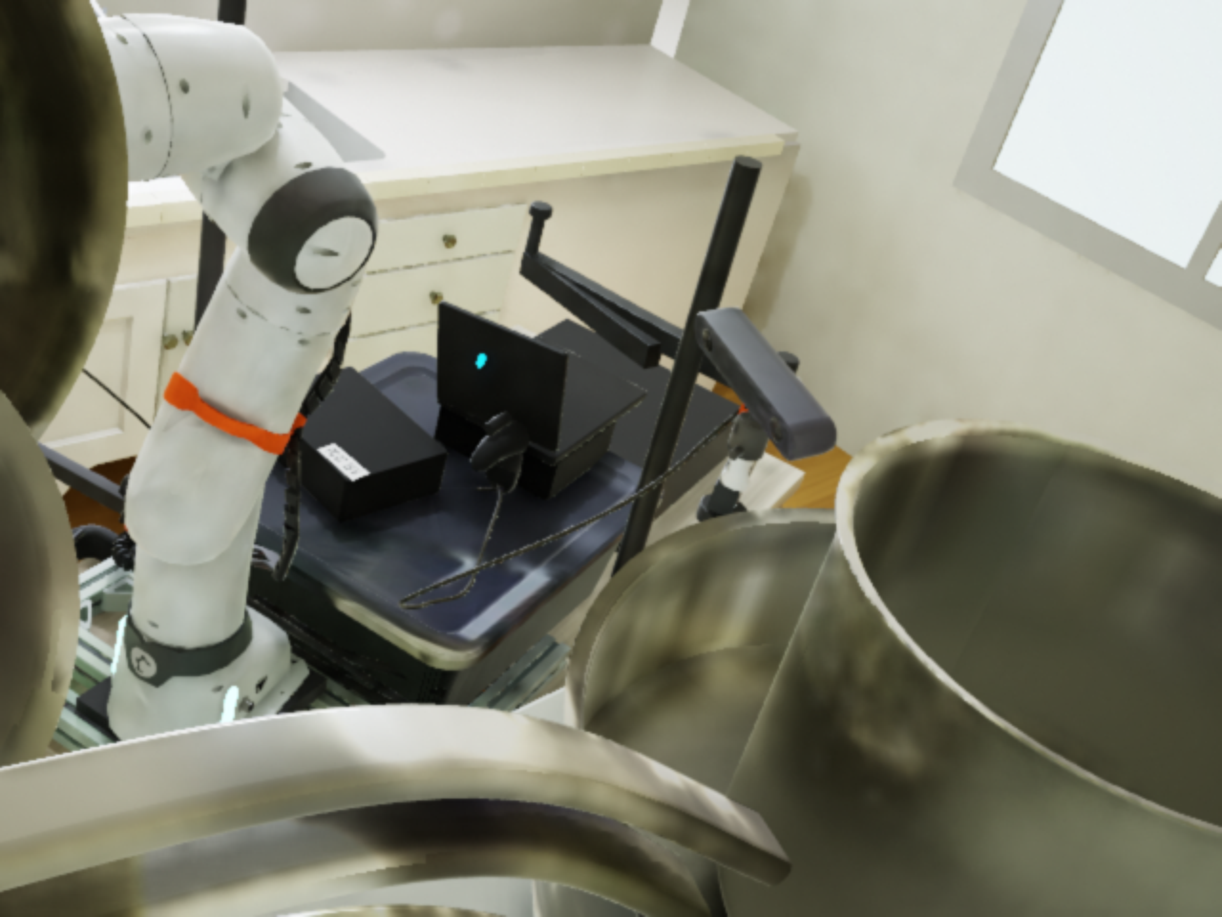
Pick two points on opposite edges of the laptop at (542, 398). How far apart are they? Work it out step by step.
Actual span: about 24.5 cm
Edges: (437, 344), (602, 429)
Apparent span = sqrt((602 - 437)^2 + (429 - 344)^2) = 186 px
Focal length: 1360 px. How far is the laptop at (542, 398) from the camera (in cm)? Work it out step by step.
Distance = focal length * actual span / apparent span = 1360 * 24.5 / 186 = 179.1 cm
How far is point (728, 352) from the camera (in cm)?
99.8
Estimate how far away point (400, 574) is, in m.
1.54
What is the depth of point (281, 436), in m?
1.22
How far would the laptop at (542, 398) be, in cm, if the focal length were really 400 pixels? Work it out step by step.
Distance = focal length * actual span / apparent span = 400 * 24.5 / 186 = 52.7 cm
